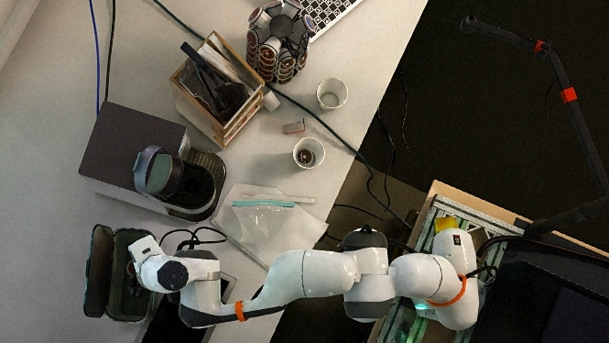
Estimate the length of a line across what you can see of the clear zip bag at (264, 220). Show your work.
Physical size ≈ 13.9 cm
Opposite edges: (264, 201), (264, 251)
Size in pixels = 251 − 201 = 50 px
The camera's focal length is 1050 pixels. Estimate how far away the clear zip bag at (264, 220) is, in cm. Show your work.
Depth = focal length × physical size / size in pixels = 1050 × 13.9 / 50 = 291.9 cm
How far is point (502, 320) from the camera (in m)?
2.842
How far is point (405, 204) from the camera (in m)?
3.860
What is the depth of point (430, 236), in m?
3.043
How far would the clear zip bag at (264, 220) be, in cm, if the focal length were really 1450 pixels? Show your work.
Depth = focal length × physical size / size in pixels = 1450 × 13.9 / 50 = 403.1 cm
